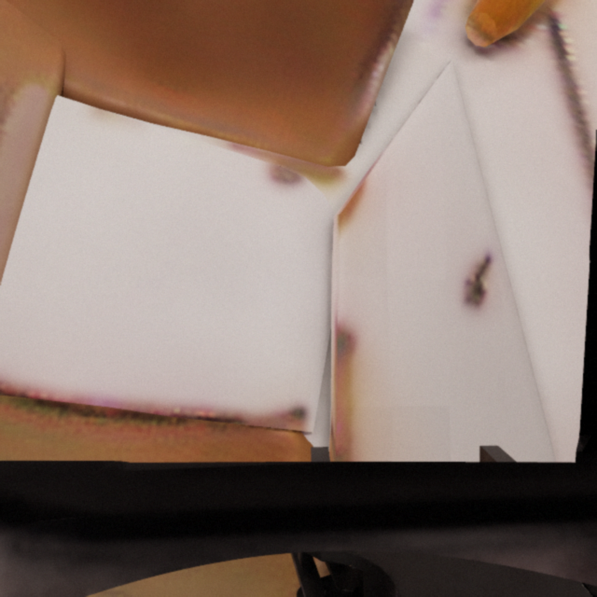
point (x=361, y=114) depth value ... 35.7 cm
farther from camera (point (x=582, y=499) vs the white flat panel at pixel (x=414, y=238)) ... The white flat panel at pixel (x=414, y=238)
measured depth of point (x=360, y=259) ... 34.1 cm
range to point (x=414, y=576) ... 10.8 cm
direct distance point (x=414, y=576)–point (x=360, y=259) ... 25.2 cm
point (x=44, y=81) z-depth ... 31.9 cm
